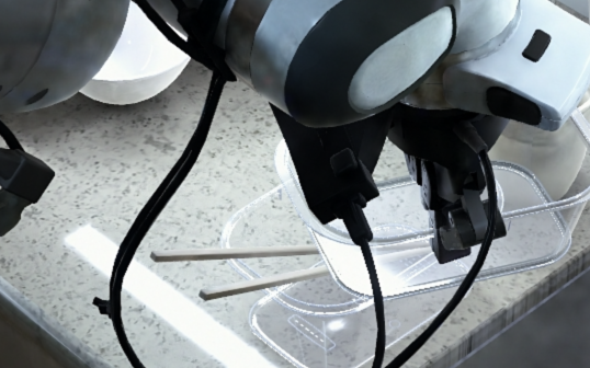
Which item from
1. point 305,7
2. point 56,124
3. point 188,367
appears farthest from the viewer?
point 56,124

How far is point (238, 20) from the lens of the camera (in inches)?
50.88

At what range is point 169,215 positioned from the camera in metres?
1.877

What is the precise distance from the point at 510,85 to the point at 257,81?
0.151m

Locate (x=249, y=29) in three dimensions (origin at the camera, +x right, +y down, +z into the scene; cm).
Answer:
(-2.3, -7.7, 128.8)

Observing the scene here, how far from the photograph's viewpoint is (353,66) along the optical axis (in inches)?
50.24

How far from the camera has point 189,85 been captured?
1988mm

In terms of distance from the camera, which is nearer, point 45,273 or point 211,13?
point 211,13

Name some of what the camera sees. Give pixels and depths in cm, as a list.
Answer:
- chopstick [262, 283]: 168.4 cm

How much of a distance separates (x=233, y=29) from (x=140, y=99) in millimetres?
649

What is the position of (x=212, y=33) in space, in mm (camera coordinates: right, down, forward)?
(-42, -76, 1305)

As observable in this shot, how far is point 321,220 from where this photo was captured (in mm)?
1390

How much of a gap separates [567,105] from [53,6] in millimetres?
387

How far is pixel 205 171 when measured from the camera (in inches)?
75.30

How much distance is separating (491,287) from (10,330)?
356 mm

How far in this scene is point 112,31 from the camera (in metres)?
1.122

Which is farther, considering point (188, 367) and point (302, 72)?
point (188, 367)

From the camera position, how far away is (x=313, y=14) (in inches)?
49.99
